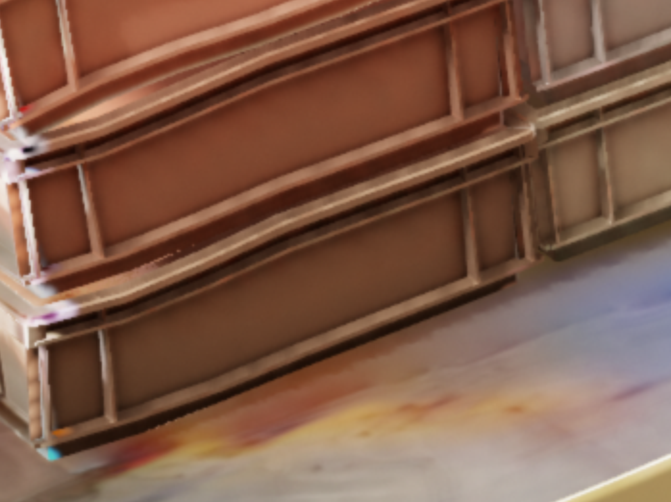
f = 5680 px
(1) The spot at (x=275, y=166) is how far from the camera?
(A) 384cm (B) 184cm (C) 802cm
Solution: A
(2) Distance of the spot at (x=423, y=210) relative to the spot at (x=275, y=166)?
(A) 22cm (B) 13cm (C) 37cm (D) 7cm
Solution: B
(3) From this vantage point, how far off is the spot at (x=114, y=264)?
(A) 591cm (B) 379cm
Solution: B
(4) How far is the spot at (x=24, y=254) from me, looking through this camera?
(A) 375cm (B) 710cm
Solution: A
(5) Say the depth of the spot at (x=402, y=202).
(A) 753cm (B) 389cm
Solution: B
